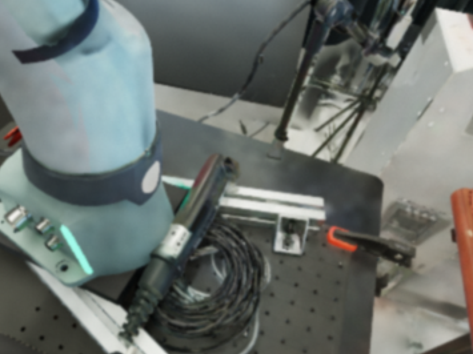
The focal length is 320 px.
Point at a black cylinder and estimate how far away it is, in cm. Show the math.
Pixel: (216, 165)
Endpoints: (121, 339), (229, 157)
Span in pixels = √((229 - 121)² + (339 - 157)²) = 212 px
Real span ≈ 25.4 cm
Depth = focal length · real span / span in pixels = 320 · 25.4 / 212 = 38.3 cm
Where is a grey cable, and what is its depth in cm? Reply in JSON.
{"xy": [247, 350], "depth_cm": 35.4}
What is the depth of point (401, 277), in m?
0.952
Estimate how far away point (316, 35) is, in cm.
45.4
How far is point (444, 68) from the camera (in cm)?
58.5
